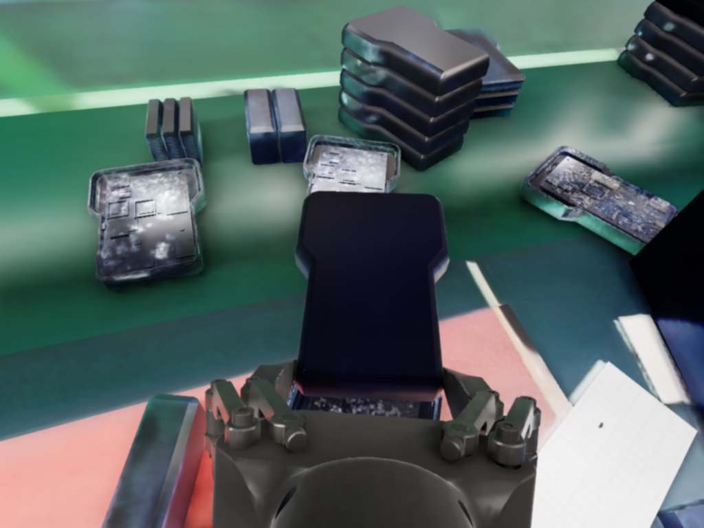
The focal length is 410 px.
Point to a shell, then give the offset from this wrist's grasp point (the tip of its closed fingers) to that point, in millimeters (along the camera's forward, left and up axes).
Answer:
(350,346), offset (-17, 11, 15)

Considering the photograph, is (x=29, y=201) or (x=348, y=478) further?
(x=29, y=201)

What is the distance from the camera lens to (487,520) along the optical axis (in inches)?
3.95

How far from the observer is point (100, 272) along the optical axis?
0.343 m

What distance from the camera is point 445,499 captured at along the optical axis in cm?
8.6

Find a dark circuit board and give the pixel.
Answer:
(143, 226)

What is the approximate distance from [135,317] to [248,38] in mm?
517

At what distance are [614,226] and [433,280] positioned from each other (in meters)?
0.281

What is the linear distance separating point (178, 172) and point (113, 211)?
0.243 ft

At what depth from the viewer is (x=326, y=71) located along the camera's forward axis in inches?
23.97

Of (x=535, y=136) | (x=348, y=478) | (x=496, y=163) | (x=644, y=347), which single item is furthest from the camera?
(x=535, y=136)

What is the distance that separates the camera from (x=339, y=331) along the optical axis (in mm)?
223

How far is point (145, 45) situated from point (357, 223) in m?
0.563

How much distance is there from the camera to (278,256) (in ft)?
1.286

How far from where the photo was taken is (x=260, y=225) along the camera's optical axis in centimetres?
41.4

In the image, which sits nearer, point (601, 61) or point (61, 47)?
point (61, 47)

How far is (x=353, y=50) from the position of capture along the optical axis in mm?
444

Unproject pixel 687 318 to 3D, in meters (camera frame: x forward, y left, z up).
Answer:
(0.334, -0.277, -0.045)

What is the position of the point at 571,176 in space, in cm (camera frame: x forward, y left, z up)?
(46.5, -25.2, 10.0)
